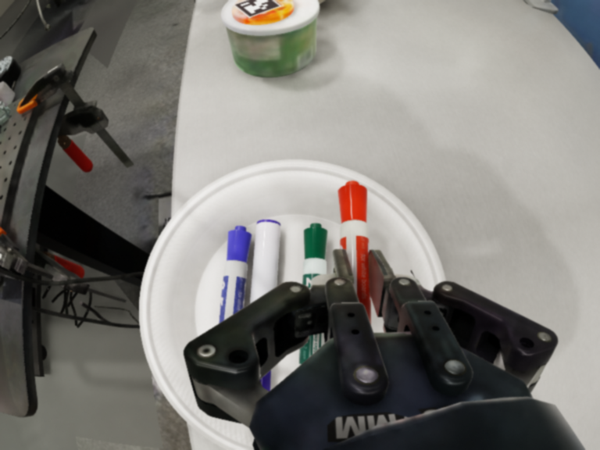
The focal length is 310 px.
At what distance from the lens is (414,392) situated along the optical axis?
0.233 feet

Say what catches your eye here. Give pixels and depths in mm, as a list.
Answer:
- green tub (288, 44): 273 mm
- thick white marker (268, 273): 217 mm

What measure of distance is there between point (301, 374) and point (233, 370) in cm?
1.9

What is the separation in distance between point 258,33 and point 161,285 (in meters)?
0.237

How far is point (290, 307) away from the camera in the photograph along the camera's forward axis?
11.3 centimetres

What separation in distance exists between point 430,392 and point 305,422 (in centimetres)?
3.5

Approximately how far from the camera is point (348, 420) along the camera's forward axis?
6.4 centimetres

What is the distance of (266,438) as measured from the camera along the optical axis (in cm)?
6.0

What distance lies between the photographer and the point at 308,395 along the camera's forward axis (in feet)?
0.237

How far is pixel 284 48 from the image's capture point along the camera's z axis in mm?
276

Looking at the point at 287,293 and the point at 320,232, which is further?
the point at 320,232

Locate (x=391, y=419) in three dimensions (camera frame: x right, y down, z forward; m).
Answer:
(0.022, 0.047, 0.063)

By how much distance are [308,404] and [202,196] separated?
0.616ft

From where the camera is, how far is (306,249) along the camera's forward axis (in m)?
0.227

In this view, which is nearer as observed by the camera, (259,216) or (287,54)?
(259,216)

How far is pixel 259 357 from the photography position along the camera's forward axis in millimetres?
108

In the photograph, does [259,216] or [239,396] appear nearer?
[239,396]

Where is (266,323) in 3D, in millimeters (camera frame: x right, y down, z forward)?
(-12, 34, 102)
